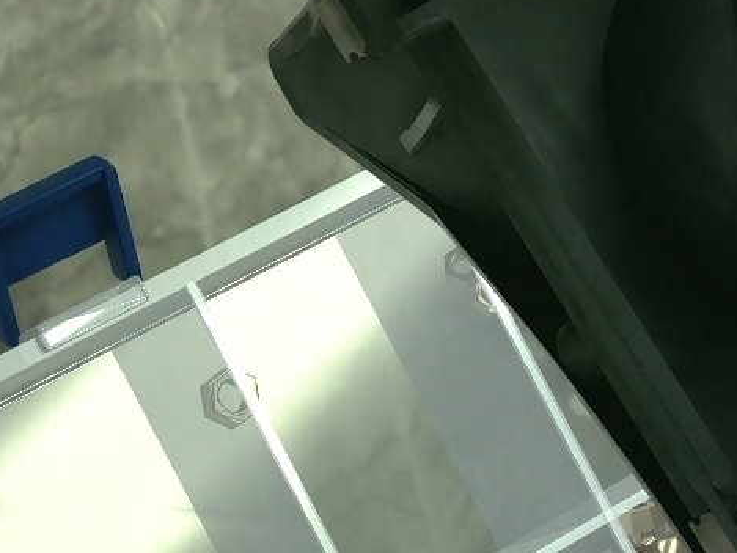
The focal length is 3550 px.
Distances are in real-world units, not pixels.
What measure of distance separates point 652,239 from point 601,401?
0.044 metres

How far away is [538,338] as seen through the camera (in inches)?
18.53

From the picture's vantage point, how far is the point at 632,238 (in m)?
0.424

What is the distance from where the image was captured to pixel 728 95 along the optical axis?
0.401m

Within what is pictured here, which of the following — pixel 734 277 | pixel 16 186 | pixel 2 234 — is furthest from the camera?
pixel 16 186

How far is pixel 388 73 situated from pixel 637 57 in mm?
78

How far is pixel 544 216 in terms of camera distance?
1.399ft

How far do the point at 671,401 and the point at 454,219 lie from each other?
7.7cm

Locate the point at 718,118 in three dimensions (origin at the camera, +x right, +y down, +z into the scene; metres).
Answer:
(0.040, -0.018, 0.404)

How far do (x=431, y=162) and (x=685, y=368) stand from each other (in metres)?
0.083

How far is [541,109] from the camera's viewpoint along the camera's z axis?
0.424m

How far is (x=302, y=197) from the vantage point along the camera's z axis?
2.011 ft

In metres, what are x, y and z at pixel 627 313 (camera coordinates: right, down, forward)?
(0.031, 0.004, 0.422)

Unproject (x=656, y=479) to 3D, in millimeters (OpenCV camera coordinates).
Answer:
(37, 26, 456)

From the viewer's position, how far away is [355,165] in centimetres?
61.8

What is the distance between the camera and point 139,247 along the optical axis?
1.964ft

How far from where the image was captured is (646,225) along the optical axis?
0.425 m

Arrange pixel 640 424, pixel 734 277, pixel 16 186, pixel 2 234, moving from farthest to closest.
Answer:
pixel 16 186 > pixel 2 234 > pixel 640 424 > pixel 734 277

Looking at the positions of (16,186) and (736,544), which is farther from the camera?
(16,186)

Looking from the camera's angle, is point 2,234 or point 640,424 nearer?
point 640,424

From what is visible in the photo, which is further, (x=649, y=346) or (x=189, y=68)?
(x=189, y=68)

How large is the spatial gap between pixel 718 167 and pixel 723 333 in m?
0.026
